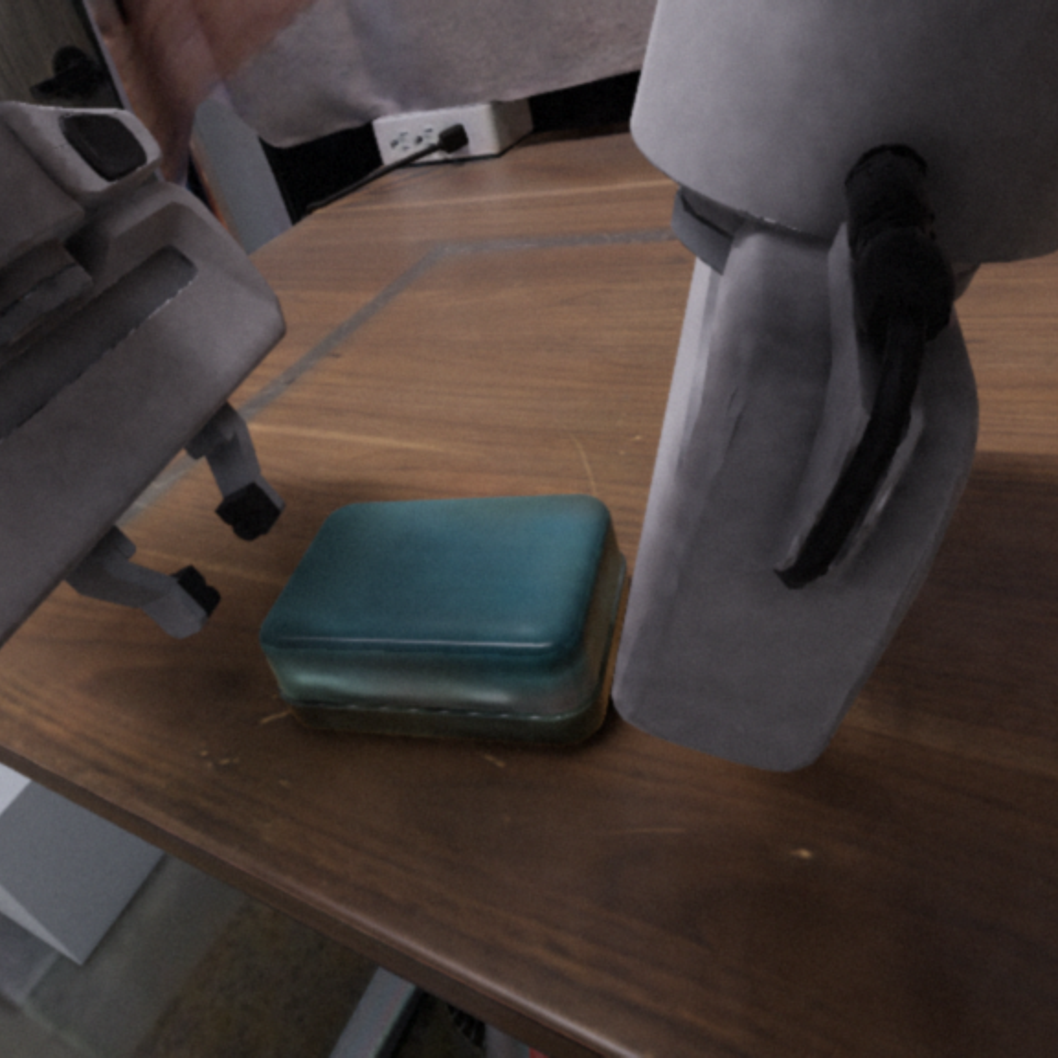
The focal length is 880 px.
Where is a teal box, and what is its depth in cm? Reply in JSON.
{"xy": [449, 627], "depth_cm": 26.4}
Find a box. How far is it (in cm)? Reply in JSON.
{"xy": [384, 720], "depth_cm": 28.6}
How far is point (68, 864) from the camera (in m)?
1.24
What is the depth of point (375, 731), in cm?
29.3
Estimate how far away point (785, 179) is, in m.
0.14
